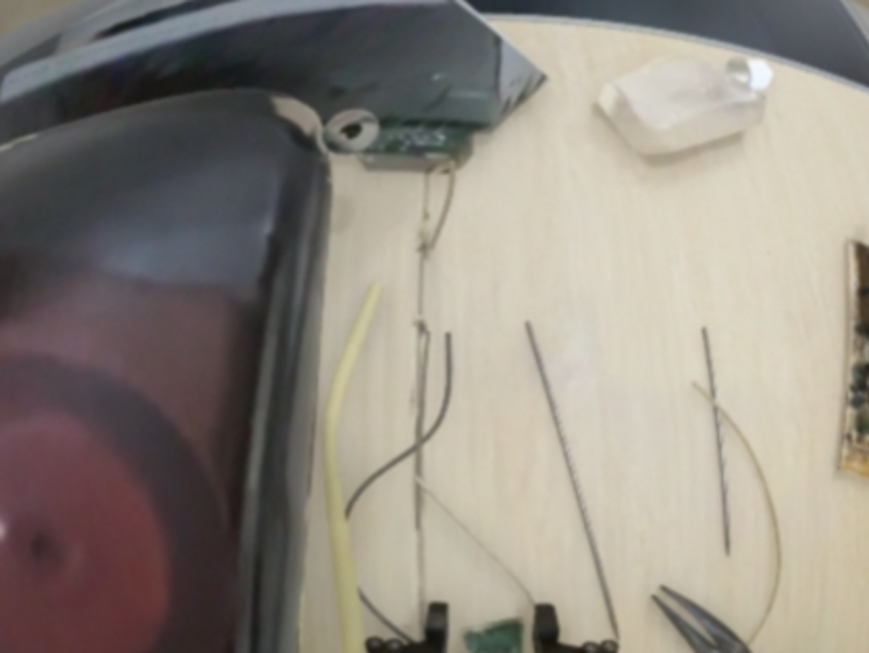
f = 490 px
Operator: In the image from the wrist camera, what shift lines the gripper up on the translucent plastic bottle located at (695, 98)?
Robot: Right by 4.7 in and up by 9.7 in
Operator: Range to the translucent plastic bottle located at (695, 98)?
Robot: Approx. 9.0 in
Operator: From the wrist cam's point of view, where is the point at (354, 105) relative to the gripper's aim, horizontally and vertically?
Robot: Left by 2.5 in and up by 8.7 in
Operator: Give me the in-plane correction for aiming the gripper at the point at (373, 304).
Robot: Left by 2.0 in and up by 5.0 in
Operator: What's the hand-relative offset to the point at (859, 425)?
Robot: Right by 7.8 in, up by 2.7 in and forward by 1.4 in
Operator: would 3 in of forward travel leave the gripper short of the point at (373, 304)
Yes or no?
Robot: No
Operator: What's the camera's distance to the point at (354, 105)?
Robot: Approx. 7.7 in
